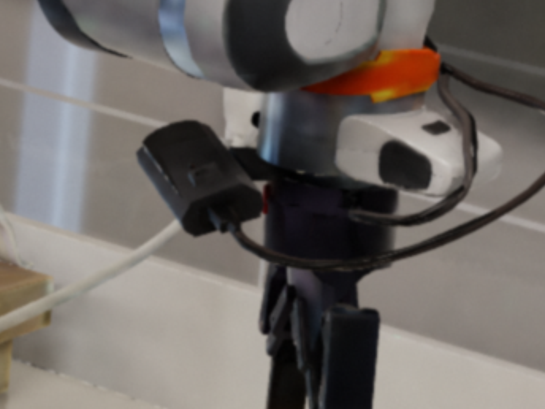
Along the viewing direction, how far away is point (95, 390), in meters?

2.52

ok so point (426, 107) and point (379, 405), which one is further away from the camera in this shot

point (379, 405)

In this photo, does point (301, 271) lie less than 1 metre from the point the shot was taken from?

no

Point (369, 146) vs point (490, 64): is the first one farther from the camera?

no

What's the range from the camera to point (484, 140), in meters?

1.76

